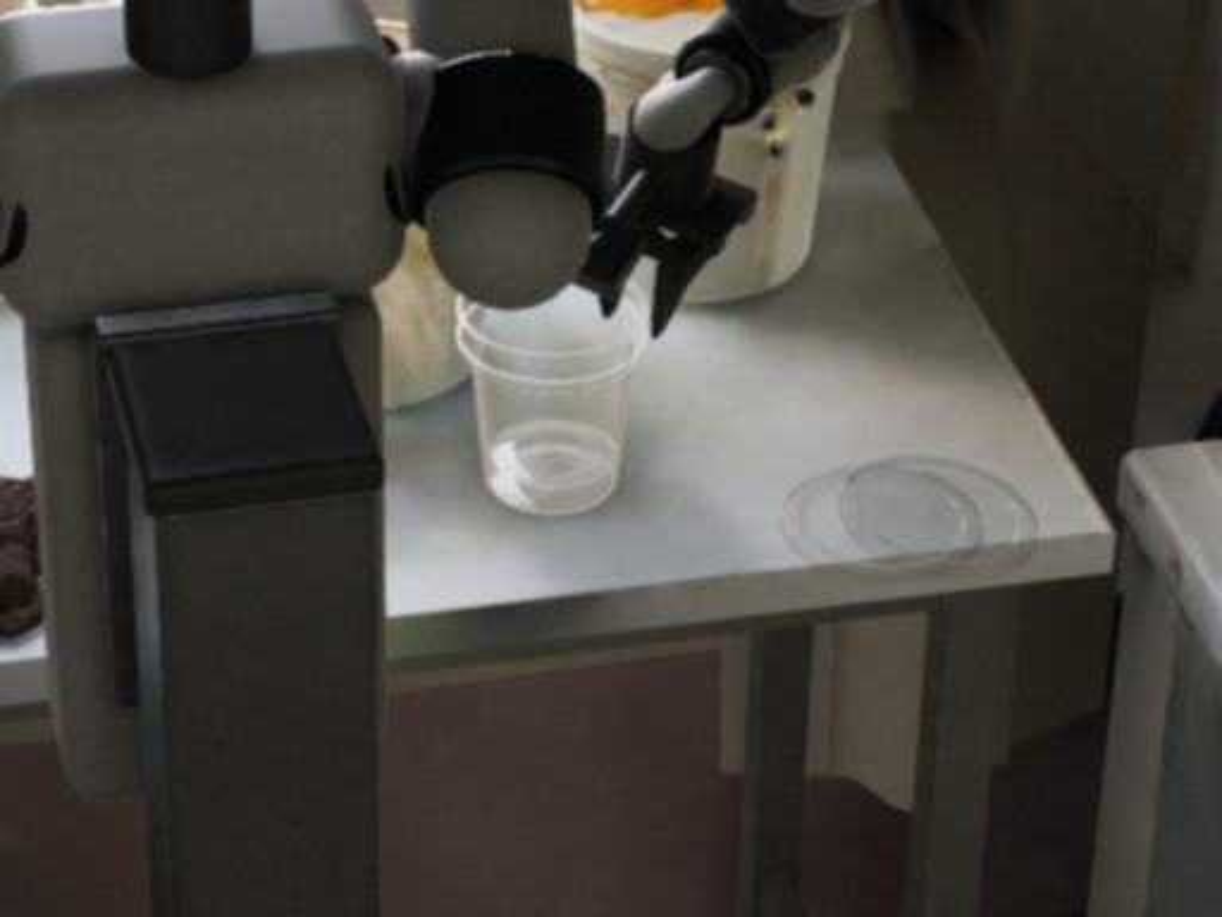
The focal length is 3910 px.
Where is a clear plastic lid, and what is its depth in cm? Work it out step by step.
Pixel: (936, 540)
Opposite edges: (840, 494), (1037, 544)
Apparent size = √((1037 − 840)² + (544 − 494)²) = 203 px
Real size ≈ 12.5 cm
Depth = focal length × real size ÷ apparent size = 3910 × 12.5 ÷ 203 = 240.8 cm
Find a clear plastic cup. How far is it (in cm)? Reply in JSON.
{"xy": [528, 447], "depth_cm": 239.5}
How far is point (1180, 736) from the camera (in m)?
2.486
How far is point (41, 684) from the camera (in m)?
2.301
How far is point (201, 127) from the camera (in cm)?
182.0
